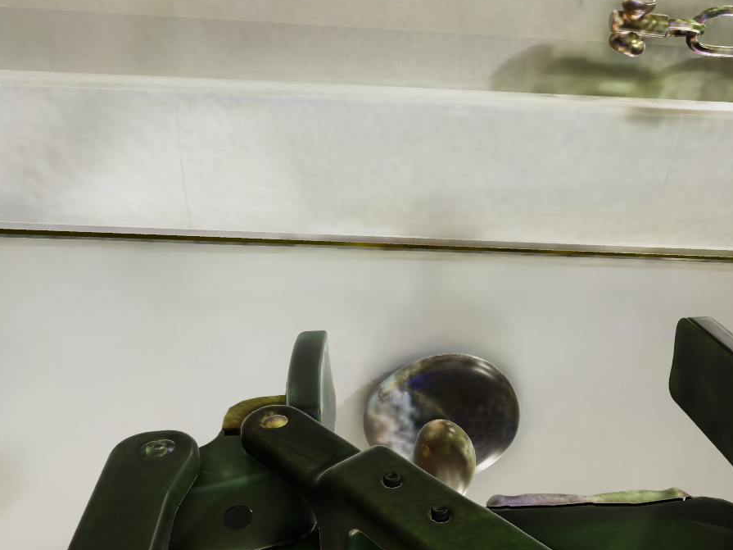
i need the depth for the point at (66, 35)
A. 18.2 cm B. 12.3 cm C. 40.0 cm D. 27.0 cm
A
From the camera's viewpoint, is the point at (22, 524) closer in than the point at (60, 100)?
A. No B. Yes
A
Between the point at (2, 337) and the point at (509, 75), which is further from where the shot was taken?
A. the point at (2, 337) B. the point at (509, 75)
A
